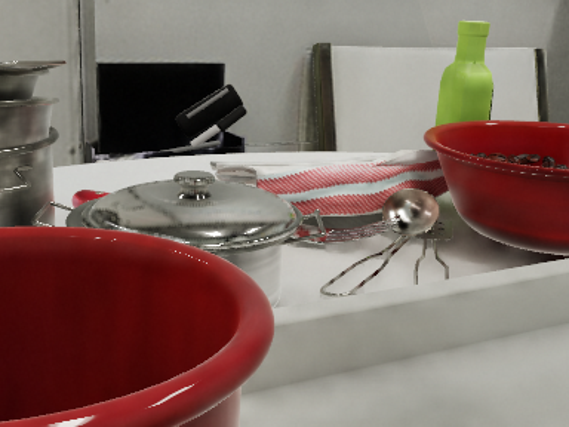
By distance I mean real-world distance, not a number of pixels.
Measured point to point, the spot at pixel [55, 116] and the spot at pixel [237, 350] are 121.8 cm apart.
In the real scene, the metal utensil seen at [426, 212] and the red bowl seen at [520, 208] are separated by 6.5 cm, point to point.
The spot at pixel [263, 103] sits 140.8 cm from the camera.
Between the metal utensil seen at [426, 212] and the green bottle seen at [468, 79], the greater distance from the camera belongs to the green bottle.
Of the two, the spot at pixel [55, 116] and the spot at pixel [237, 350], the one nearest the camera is the spot at pixel [237, 350].
